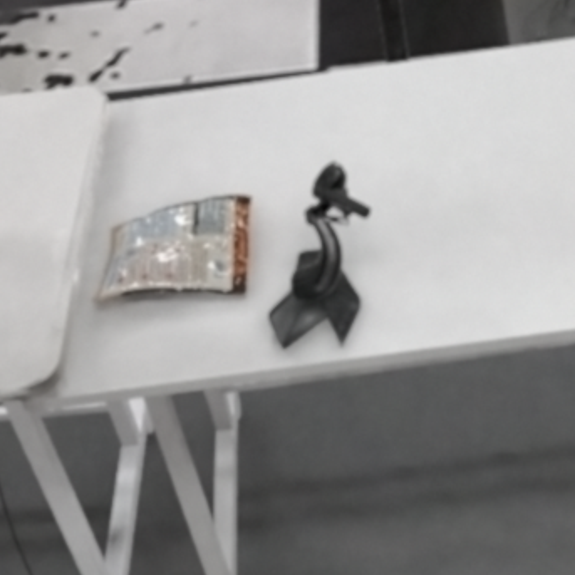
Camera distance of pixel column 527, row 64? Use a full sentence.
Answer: The camera is separated from pixel column 527, row 64 by 7.0 feet.
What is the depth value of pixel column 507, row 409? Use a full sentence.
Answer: The depth of pixel column 507, row 409 is 8.5 feet.
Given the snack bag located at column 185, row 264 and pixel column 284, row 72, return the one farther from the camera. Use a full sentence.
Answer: Seen from the camera, of the snack bag located at column 185, row 264 and pixel column 284, row 72 the further one is pixel column 284, row 72.
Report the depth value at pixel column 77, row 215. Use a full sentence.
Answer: From the viewpoint of this photo, pixel column 77, row 215 is 6.5 feet away.
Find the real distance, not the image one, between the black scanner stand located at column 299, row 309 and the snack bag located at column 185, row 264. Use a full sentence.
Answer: The Euclidean distance from the black scanner stand located at column 299, row 309 to the snack bag located at column 185, row 264 measures 0.6 feet.
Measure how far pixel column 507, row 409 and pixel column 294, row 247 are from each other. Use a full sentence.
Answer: The actual distance between pixel column 507, row 409 and pixel column 294, row 247 is close to 2.7 feet.
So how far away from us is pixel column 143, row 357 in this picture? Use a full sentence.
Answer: Along the camera's viewing axis, pixel column 143, row 357 is 6.0 feet out.
